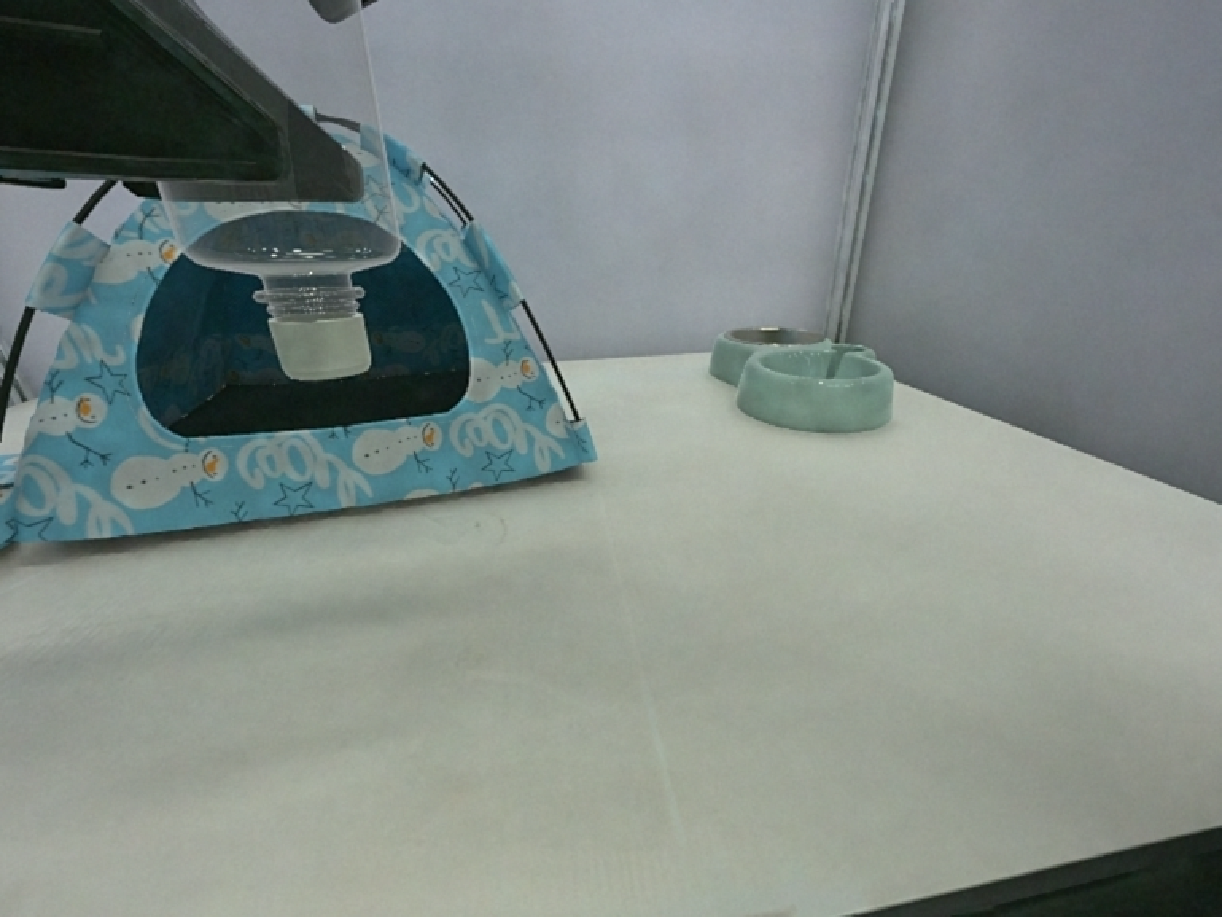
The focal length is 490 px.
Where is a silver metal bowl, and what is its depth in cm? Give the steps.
Pixel: (804, 339)
Edges: (724, 333), (825, 339)
Span in pixels = sqrt((825 - 724)^2 + (339 - 333)^2) = 101 px
Physical span ≈ 13.1 cm
Depth = focal length * physical span / span in pixels = 490 * 13.1 / 101 = 63.6 cm
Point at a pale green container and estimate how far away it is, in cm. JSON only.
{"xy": [861, 382], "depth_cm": 46.1}
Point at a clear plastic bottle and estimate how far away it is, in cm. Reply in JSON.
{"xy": [256, 50], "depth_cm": 11.1}
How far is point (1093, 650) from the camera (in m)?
0.225
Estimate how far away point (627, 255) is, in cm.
74.3
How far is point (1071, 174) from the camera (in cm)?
47.4
